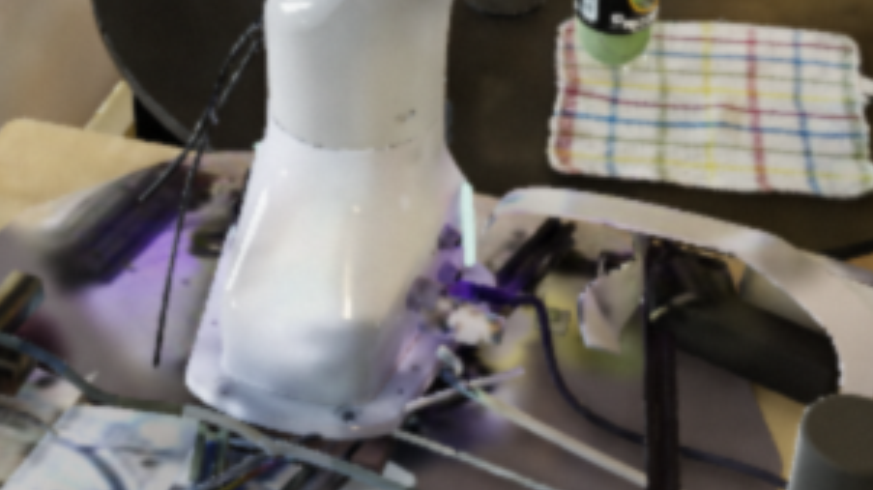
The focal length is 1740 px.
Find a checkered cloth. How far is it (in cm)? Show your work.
Position in the image: (625, 126)
Edges: (559, 92), (863, 115)
Size in the image = √((863 - 559)² + (115 - 92)²) = 305 px
Actual size ≈ 27.8 cm
Depth = focal length × actual size / size in the image = 1740 × 27.8 / 305 = 158.6 cm
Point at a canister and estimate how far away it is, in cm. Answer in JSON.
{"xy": [613, 10], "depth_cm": 152.8}
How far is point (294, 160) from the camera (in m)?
1.062
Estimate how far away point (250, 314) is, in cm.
104.4
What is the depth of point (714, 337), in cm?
112.7
